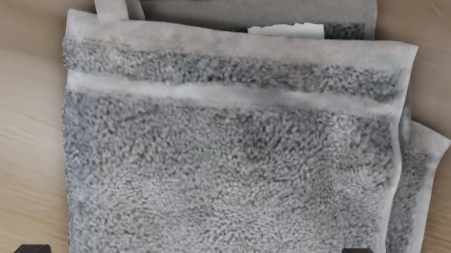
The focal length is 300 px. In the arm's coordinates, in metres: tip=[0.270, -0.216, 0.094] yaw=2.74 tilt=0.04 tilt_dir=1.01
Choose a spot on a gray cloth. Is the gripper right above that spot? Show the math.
Gray cloth: at (220, 186)
Going straight down, the gripper lands at: (199, 187)
Offset right in the picture ~ 0.010 m
Offset up in the picture ~ 0.001 m
Picture right, in the arm's axes = (cos(yaw), sin(yaw)) = (cos(2.74), sin(2.74)) = (-0.920, 0.391)
Picture up, in the arm's axes = (-sin(yaw), cos(yaw)) = (-0.391, -0.920)
Move = offset right * picture right + offset up * picture up = 0.010 * (-0.920, 0.391) + 0.001 * (-0.391, -0.920) = (-0.010, 0.003) m
Goal = tip + move = (0.270, -0.216) + (-0.010, 0.003) = (0.260, -0.213) m
Distance to move = sqrt((-0.010)**2 + 0.003**2) = 0.010 m
Lined up (within 0.02 m)? 0.010 < 0.02, so yes
